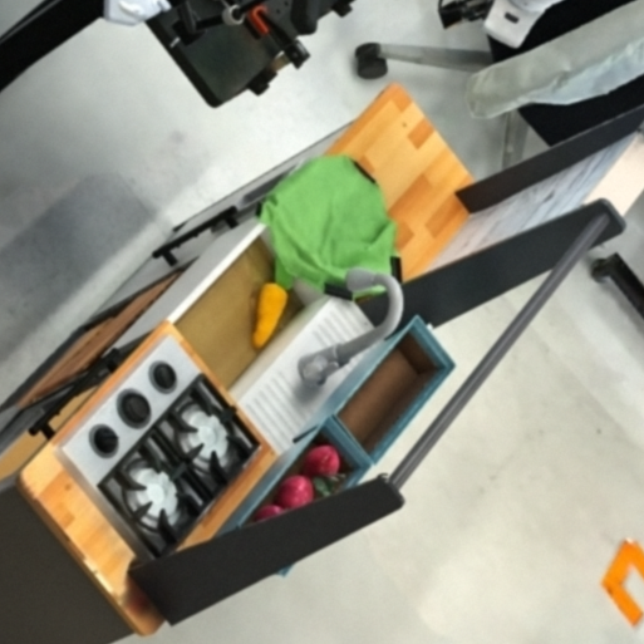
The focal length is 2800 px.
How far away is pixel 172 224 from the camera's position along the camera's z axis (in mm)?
4911

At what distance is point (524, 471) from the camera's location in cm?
528.2

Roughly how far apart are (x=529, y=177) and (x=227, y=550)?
101.7cm

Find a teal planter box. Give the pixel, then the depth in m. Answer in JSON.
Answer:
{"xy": [388, 384], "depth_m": 4.140}

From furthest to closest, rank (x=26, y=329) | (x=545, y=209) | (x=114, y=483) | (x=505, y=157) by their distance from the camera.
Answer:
1. (x=505, y=157)
2. (x=26, y=329)
3. (x=545, y=209)
4. (x=114, y=483)

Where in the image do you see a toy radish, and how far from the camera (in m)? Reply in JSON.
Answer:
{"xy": [324, 463], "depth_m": 3.920}

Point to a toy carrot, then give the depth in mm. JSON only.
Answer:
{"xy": [284, 281], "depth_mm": 4319}

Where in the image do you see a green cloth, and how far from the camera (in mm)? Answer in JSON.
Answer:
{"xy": [323, 239], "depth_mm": 4296}

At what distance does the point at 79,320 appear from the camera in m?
4.697

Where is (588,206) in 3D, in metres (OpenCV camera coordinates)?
(0.378, -0.164, 3.976)

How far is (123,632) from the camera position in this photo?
3.906m

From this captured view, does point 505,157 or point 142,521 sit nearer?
point 142,521

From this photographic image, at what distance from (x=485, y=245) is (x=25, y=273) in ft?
2.679

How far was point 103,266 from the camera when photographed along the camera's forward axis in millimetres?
4773

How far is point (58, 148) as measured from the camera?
15.739ft

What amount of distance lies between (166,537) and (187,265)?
690 millimetres

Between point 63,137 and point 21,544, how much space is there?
1102 millimetres

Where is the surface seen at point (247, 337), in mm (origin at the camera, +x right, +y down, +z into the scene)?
(-113, 23, 4273)

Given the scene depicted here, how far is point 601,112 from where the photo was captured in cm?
506.0

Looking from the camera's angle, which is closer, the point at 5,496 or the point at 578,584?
the point at 5,496

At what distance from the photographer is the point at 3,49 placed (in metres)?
4.611
